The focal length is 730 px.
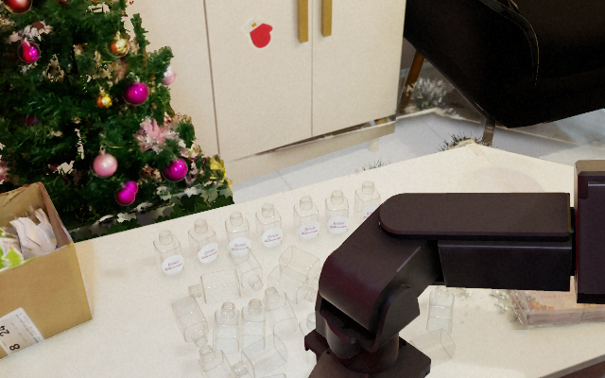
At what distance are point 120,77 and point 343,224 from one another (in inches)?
17.32

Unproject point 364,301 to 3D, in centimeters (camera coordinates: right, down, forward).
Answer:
(4.9, 8.9, 57.7)

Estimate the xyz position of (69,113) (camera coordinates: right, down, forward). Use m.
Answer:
(-0.369, -0.119, 1.163)

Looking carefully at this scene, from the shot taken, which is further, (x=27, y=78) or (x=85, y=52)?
(x=85, y=52)

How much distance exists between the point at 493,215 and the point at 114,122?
0.75 m

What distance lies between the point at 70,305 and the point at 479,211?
47.0 centimetres

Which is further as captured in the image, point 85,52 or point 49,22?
point 85,52

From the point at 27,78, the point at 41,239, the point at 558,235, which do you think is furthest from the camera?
the point at 27,78

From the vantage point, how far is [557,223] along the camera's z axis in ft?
1.83

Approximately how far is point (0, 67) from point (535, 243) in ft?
2.76

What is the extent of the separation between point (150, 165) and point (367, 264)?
70.1 cm

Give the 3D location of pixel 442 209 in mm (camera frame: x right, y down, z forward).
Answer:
(113, 16, 592)

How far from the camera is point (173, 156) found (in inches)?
46.75

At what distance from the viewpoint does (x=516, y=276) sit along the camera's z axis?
591 millimetres

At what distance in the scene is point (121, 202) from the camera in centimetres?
114.3

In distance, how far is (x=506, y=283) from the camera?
601mm

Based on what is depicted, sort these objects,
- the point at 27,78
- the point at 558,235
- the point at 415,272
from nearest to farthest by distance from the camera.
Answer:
the point at 558,235 < the point at 415,272 < the point at 27,78

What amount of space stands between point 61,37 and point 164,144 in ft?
0.76

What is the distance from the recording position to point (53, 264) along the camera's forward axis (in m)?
0.76

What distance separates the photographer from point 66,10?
3.524 feet

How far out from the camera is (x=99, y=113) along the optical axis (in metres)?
1.13

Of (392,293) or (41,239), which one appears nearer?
(392,293)

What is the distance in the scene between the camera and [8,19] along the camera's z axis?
106.2 centimetres
